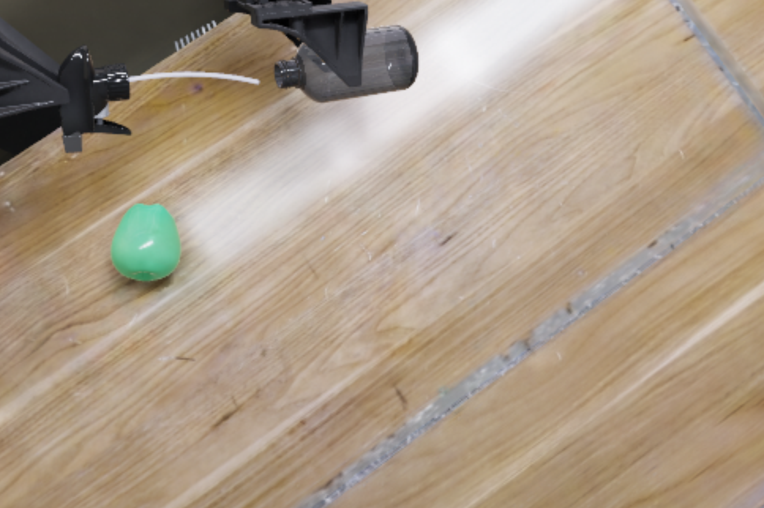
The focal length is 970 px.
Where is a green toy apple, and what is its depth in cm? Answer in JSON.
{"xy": [147, 253], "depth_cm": 94.3}
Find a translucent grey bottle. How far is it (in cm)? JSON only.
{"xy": [318, 81], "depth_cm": 87.3}
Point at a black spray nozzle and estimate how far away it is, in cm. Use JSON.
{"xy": [78, 117], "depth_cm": 82.0}
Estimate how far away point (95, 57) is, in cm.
193.2
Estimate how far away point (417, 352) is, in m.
1.003
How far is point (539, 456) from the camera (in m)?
0.990
